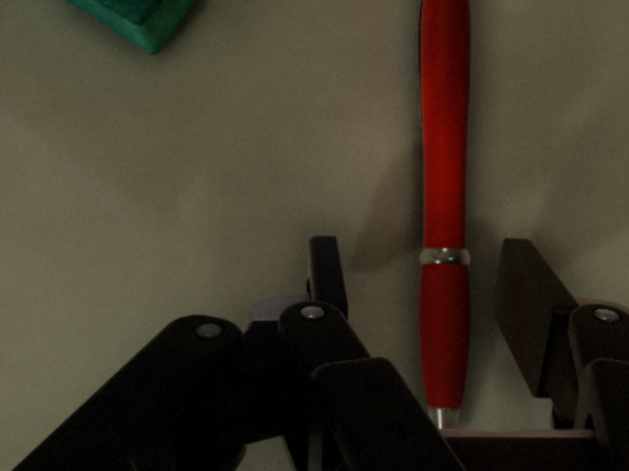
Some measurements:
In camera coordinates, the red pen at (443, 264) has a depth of 17.2 cm.
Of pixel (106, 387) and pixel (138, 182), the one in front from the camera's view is pixel (106, 387).
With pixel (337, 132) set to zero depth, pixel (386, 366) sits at -8.6 cm.
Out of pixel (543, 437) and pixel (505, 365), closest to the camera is pixel (543, 437).
